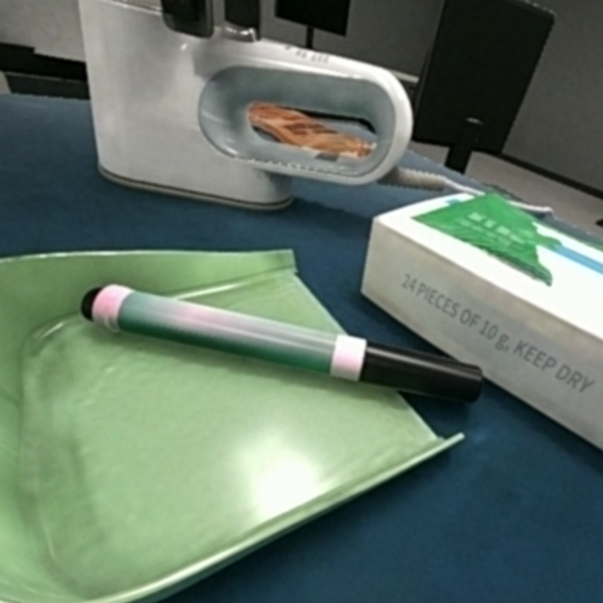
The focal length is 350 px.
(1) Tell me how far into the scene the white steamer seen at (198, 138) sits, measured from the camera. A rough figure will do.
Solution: 9in
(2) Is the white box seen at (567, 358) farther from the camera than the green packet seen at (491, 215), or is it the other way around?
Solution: the green packet
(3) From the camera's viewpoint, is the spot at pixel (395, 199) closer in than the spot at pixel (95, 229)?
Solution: no
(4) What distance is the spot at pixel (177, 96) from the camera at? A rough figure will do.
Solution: 9in
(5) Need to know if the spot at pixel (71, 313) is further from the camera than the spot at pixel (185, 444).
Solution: yes
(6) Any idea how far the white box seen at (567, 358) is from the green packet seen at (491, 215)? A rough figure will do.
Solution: 4in
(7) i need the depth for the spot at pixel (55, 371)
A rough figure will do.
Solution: 5in
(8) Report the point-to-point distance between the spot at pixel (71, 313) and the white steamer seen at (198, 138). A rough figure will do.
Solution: 5in
